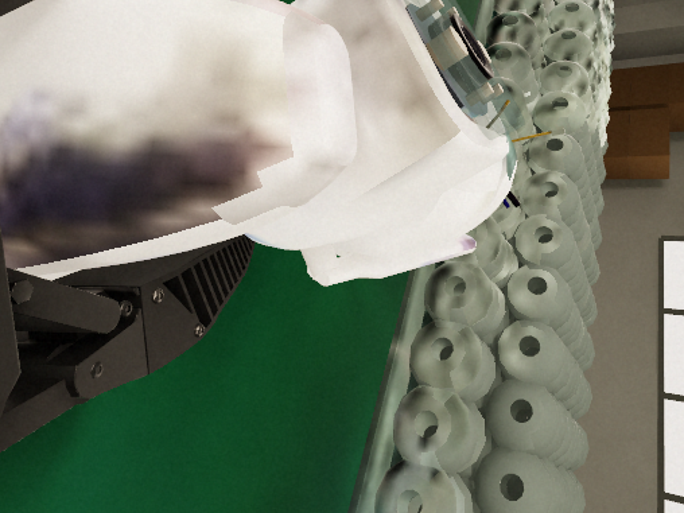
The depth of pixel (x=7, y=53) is 116mm.
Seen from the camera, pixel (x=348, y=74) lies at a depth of 111mm.
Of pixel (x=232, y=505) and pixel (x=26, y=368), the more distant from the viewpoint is pixel (x=232, y=505).
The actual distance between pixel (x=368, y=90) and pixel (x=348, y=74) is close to 6mm.
